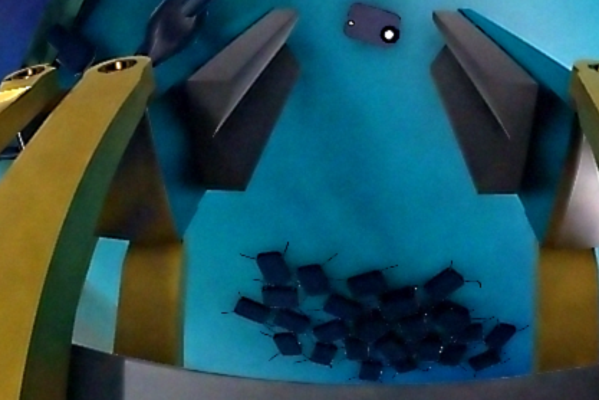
Q1. How long is the small dark block at (374, 28)? Round it.
A1. 2 cm

Q2. Tell me how far into the scene the dark electronic component at (273, 262) sits, measured from the camera.
1. 65 cm
2. 19 cm
3. 11 cm
4. 35 cm
A2. 2

Q3. how far the dark electronic component at (273, 262) from the black cable at (164, 42)
1. 3 cm
2. 12 cm
3. 6 cm
A3. 2

Q4. How far off is the small dark block at (374, 28) from whoever took this picture?
1. 15 cm
2. 7 cm
A4. 1

